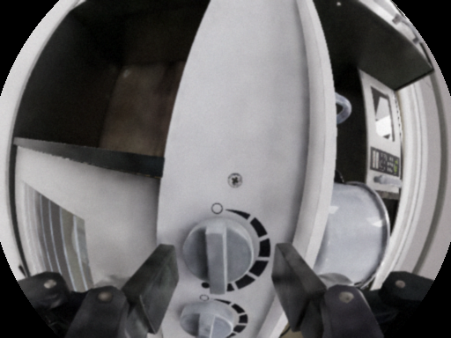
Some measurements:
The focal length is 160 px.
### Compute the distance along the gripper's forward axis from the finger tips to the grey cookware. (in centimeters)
The grey cookware is 3.6 centimetres ahead.

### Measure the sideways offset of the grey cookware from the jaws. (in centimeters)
I'd say 14.1 centimetres right.

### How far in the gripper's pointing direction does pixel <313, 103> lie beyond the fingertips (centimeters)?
Around 2.3 centimetres to go.

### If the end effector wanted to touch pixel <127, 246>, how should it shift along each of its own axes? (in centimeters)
It's 7.7 centimetres left, 1.5 centimetres down and 3.2 centimetres forward.

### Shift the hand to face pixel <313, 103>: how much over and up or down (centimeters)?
Move 5.9 centimetres right and 9.0 centimetres up.

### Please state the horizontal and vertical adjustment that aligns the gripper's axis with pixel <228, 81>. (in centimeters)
0.2 centimetres right and 10.3 centimetres up.

